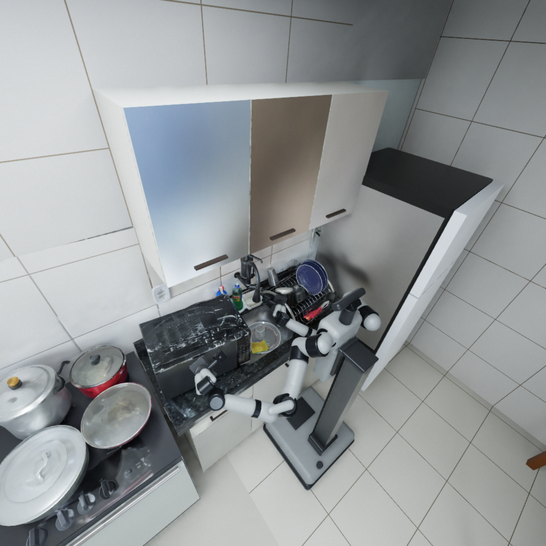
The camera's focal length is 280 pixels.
camera-to-large round pan at (56, 505) distance (m)	0.98
range to the point at (326, 446) (m)	1.81
the point at (296, 247) range from camera (m)	2.04
range to the point at (34, 314) (m)	1.12
the pressure cooker at (35, 407) z distance from camera (m)	1.06
